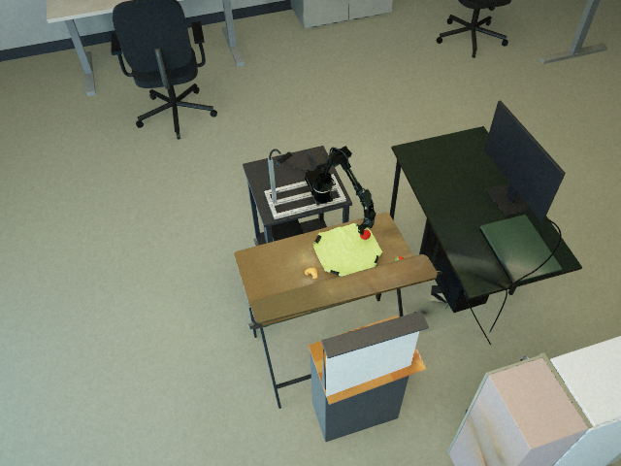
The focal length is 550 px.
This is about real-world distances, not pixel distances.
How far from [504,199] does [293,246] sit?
117.1 cm

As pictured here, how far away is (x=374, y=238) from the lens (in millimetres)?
2699

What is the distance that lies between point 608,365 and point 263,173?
183.8 centimetres

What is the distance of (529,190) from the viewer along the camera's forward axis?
2707 mm

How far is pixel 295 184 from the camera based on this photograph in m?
2.899

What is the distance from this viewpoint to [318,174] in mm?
2847

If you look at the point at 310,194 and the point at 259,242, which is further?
the point at 259,242

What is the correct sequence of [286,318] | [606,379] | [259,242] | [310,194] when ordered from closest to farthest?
1. [606,379]
2. [286,318]
3. [310,194]
4. [259,242]

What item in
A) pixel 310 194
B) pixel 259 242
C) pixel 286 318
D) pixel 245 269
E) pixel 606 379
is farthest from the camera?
pixel 259 242

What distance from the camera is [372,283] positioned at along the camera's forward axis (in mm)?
2373

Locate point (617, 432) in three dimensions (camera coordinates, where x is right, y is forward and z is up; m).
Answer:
(1.169, 2.106, -0.759)

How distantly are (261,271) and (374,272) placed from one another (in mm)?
536

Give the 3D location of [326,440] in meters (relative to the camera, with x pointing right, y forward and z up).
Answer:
(0.080, 2.764, -1.035)

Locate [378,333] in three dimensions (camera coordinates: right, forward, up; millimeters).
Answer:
(258, 2089, -379)

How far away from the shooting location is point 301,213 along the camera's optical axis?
109.86 inches

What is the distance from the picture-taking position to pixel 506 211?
2.895 m

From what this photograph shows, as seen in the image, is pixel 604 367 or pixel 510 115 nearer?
pixel 604 367

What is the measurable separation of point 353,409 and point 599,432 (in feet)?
3.351

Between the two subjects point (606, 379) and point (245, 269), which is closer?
point (606, 379)

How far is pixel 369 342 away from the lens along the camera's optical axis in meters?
2.066

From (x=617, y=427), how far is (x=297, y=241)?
1.524 m

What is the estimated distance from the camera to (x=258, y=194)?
9.449ft

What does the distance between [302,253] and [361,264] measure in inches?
11.32
